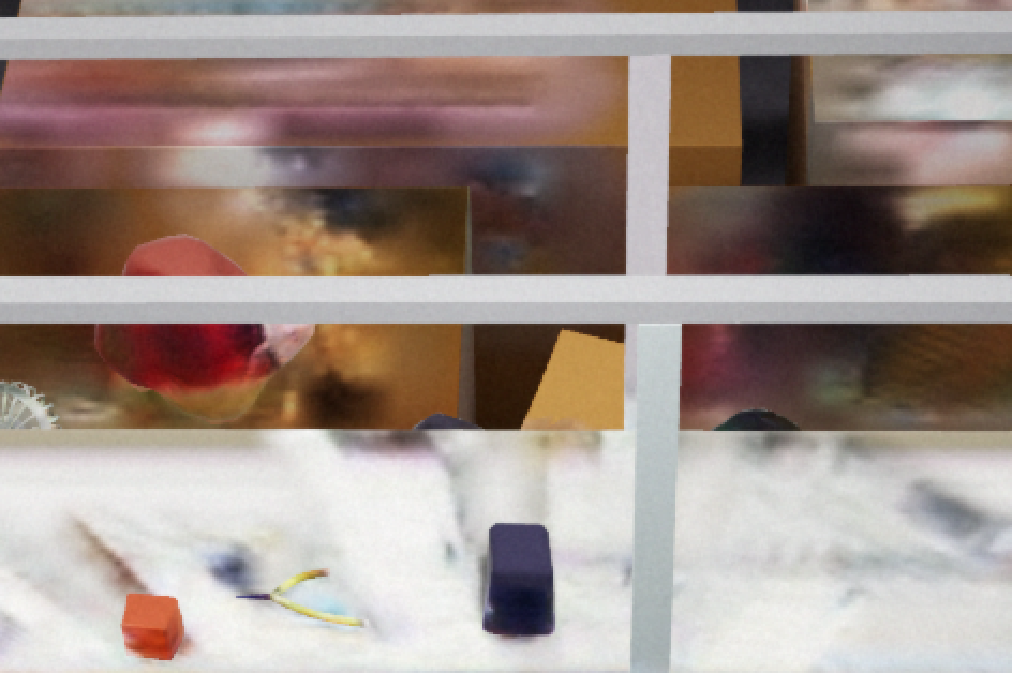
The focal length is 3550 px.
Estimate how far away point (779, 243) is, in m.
4.960
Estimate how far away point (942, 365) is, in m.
4.749
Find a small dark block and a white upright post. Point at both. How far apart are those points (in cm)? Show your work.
Small dark block: pixel (526, 614), depth ≈ 373.7 cm
White upright post: pixel (655, 397), depth ≈ 338.6 cm
Offset in the image plane ≈ 22.5 cm
Depth offset = 373.7 − 338.6 = 35.1 cm
Total distance = √(offset in the image plane² + depth offset²) = √(22.5² + 35.1²) = 41.7 cm
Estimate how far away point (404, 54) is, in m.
3.665
